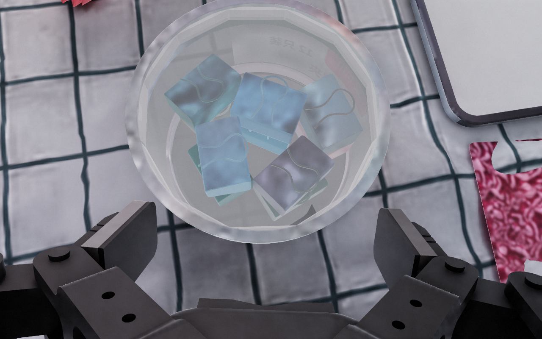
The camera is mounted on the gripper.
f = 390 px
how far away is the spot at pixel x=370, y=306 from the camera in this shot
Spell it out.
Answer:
Eight inches
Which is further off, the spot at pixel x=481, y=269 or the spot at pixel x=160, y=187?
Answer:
The spot at pixel x=481, y=269
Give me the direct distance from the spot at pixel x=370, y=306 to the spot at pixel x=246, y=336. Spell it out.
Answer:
Five inches
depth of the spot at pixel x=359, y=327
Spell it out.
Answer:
Three inches
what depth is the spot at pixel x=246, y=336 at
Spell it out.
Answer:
Three inches
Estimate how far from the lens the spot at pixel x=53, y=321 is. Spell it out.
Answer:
Four inches
